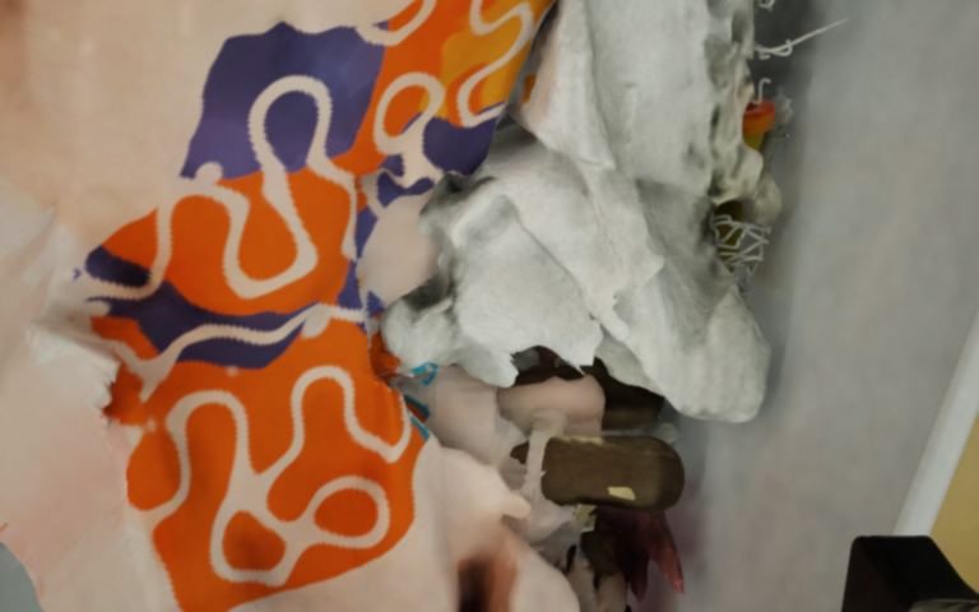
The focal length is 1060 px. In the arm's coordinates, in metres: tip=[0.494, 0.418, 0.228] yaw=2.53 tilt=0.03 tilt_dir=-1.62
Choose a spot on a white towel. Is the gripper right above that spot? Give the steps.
White towel: pixel (593, 105)
Spot straight below the gripper: (466, 210)
Offset right in the image: about 0.032 m
Offset up in the image: about 0.028 m
Image right, in the arm's axes = (cos(yaw), sin(yaw)) = (cos(2.53), sin(2.53)) = (-0.819, 0.574)
Image up, in the arm's axes = (-sin(yaw), cos(yaw)) = (-0.574, -0.819)
Move = offset right * image right + offset up * image up = 0.032 * (-0.819, 0.574) + 0.028 * (-0.574, -0.819) = (-0.042, -0.005) m
Target = tip + move = (0.494, 0.418) + (-0.042, -0.005) = (0.452, 0.413) m
Length of the move = sqrt((-0.042)^2 + (-0.005)^2) = 0.042 m
Lined up (within 0.02 m)? 0.042 >= 0.02, so no
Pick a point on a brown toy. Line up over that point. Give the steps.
Brown toy: pixel (658, 476)
Spot straight below the gripper: (466, 210)
Offset right in the image: about 0.056 m
Offset up in the image: about -0.084 m
Image right, in the arm's axes = (cos(yaw), sin(yaw)) = (cos(2.53), sin(2.53)) = (-0.819, 0.574)
Image up, in the arm's axes = (-sin(yaw), cos(yaw)) = (-0.574, -0.819)
Move = offset right * image right + offset up * image up = 0.056 * (-0.819, 0.574) + (-0.084) * (-0.574, -0.819) = (0.002, 0.101) m
Target = tip + move = (0.494, 0.418) + (0.002, 0.101) = (0.496, 0.519) m
Length of the move = sqrt(0.002^2 + 0.101^2) = 0.101 m
Already lined up (within 0.02 m)? 0.101 >= 0.02, so no
